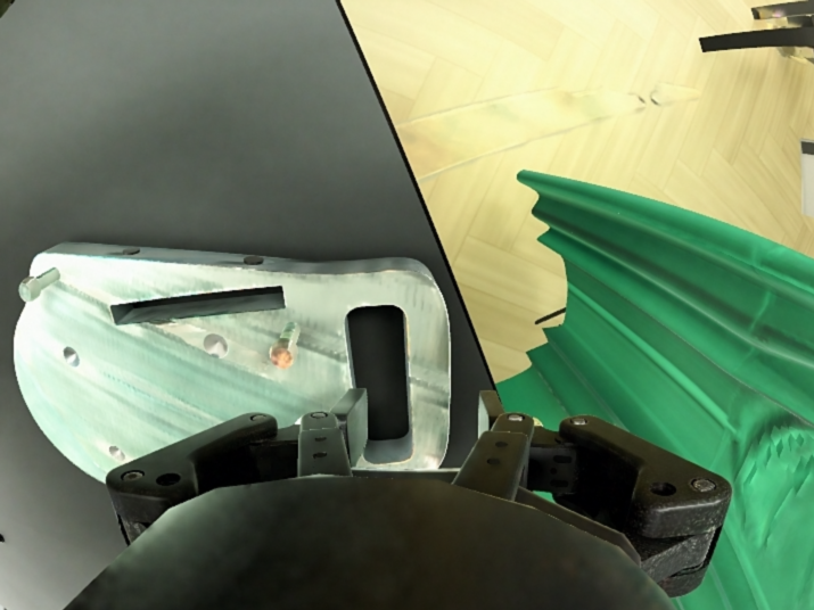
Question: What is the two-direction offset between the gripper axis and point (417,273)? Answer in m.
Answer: left: 0.002; up: 0.057

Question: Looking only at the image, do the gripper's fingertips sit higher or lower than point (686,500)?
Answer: Higher.

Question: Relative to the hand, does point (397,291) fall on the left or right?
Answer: left

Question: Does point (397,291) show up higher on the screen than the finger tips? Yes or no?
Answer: Yes.

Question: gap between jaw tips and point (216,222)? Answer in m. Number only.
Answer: 0.128

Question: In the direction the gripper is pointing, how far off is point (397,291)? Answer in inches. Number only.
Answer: 0.4

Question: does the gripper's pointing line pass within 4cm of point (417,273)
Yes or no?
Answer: No.

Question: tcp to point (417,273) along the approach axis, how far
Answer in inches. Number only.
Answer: 0.4

